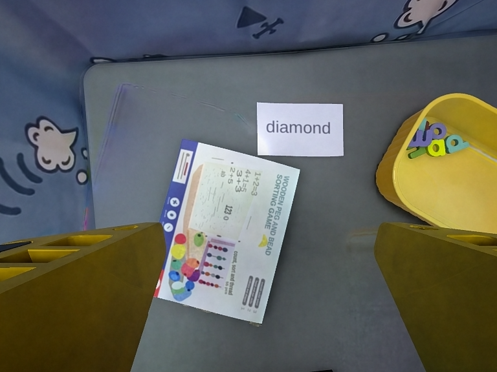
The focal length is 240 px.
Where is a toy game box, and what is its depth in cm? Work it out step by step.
Location: (225, 225)
Opposite edges: (200, 310), (240, 153)
Span in the image = sqrt((240 - 200)^2 + (310 - 153)^2) = 162 px
True span: about 21.4 cm
Depth = focal length * true span / span in the image = 240 * 21.4 / 162 = 31.7 cm
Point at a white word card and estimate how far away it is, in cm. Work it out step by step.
Location: (301, 132)
Opposite edges: (257, 128), (342, 130)
Span in the image = sqrt((342 - 257)^2 + (130 - 128)^2) = 85 px
True span: about 12.3 cm
Depth = focal length * true span / span in the image = 240 * 12.3 / 85 = 34.7 cm
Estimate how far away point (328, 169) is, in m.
0.355
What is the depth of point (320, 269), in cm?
35.4
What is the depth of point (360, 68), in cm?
35.6
